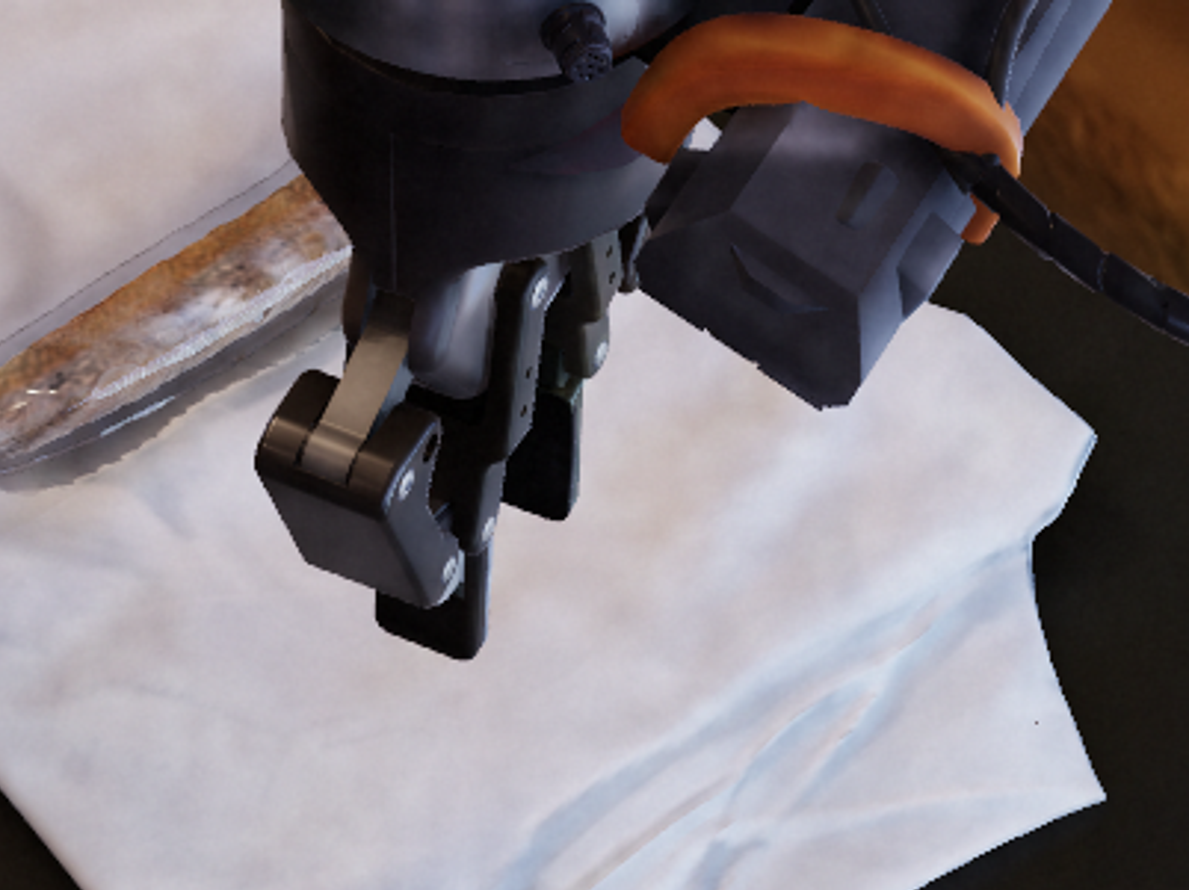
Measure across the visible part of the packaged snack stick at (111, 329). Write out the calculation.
True size ≈ 3.3 cm
Edge pixels: (84, 286), (159, 407)
Size in pixels = sqrt((159 - 84)^2 + (407 - 286)^2) = 142 px
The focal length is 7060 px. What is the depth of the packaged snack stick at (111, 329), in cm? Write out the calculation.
Depth = focal length * true size / size in pixels = 7060 * 3.3 / 142 = 164.1 cm
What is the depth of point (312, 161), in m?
1.254
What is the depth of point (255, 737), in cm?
157.6
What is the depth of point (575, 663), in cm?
159.1
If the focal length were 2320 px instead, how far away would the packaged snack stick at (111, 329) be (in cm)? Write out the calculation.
Depth = focal length * true size / size in pixels = 2320 * 3.3 / 142 = 53.9 cm
